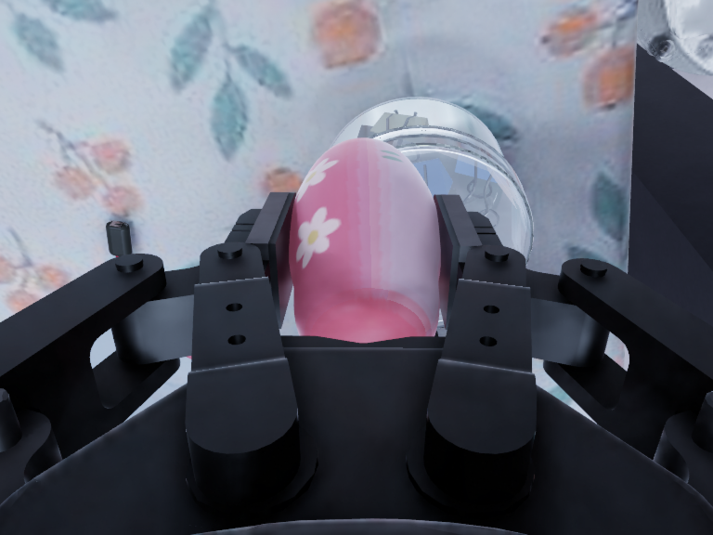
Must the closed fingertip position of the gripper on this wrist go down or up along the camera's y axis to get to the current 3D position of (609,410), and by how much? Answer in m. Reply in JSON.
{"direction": "down", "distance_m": 0.036}

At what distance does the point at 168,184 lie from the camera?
0.280m

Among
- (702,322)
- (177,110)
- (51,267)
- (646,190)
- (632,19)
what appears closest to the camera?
(702,322)

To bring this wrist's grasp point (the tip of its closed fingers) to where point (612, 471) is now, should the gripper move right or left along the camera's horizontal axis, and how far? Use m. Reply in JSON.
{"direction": "right", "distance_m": 0.028}

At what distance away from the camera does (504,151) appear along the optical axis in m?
0.263

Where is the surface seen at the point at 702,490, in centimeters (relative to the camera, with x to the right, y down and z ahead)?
(4.5, 2.9, 7.0)

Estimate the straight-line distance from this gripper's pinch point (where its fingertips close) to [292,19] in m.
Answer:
0.124

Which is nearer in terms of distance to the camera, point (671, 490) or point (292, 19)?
point (671, 490)

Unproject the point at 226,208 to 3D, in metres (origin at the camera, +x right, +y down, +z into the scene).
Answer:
(-0.066, -0.030, 0.287)

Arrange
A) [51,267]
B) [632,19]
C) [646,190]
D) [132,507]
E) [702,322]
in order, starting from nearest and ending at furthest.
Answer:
[132,507]
[702,322]
[632,19]
[51,267]
[646,190]

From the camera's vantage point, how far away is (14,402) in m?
0.082

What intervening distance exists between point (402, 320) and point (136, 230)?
0.735 feet

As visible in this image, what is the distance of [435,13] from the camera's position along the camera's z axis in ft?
0.746

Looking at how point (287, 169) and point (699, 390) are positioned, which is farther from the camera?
point (287, 169)

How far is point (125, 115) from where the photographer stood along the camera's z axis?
0.259 meters

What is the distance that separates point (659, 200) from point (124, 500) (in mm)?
519

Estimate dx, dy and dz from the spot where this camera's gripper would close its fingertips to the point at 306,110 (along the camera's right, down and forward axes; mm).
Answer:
(-25, -62, 100)

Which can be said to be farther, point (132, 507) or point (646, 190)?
point (646, 190)

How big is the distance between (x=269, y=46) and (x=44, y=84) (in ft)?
0.338

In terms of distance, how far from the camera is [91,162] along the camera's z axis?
274 millimetres

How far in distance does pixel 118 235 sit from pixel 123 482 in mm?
247

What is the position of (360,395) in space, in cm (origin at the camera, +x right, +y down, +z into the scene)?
(0.1, 1.8, 7.7)

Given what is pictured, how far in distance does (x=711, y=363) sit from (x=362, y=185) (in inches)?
3.21

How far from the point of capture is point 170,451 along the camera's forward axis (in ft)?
0.223

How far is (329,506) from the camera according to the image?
6.1 cm

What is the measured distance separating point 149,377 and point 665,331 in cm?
9.4

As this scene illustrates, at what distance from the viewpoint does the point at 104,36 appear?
0.782 feet
